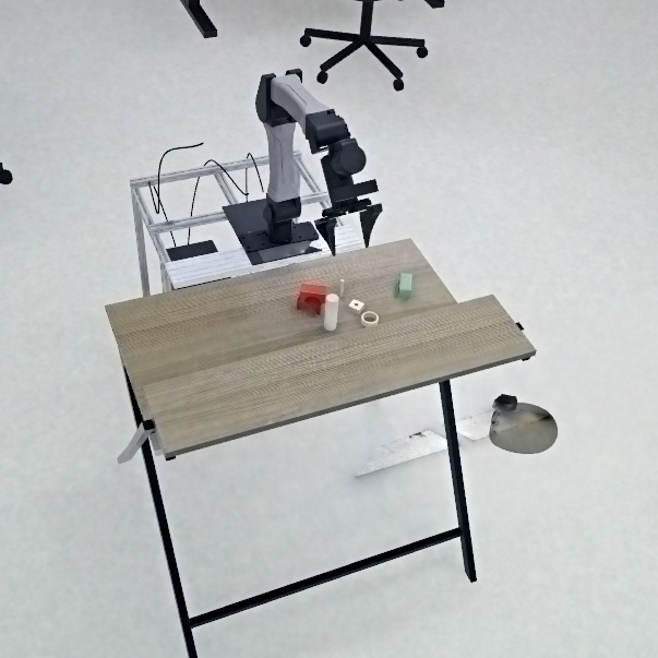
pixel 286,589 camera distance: 2.3 m
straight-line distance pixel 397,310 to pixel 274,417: 0.6 m
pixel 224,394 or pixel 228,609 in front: pixel 224,394
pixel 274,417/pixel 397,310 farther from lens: pixel 397,310
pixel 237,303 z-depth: 2.1 m
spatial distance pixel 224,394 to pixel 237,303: 0.4 m
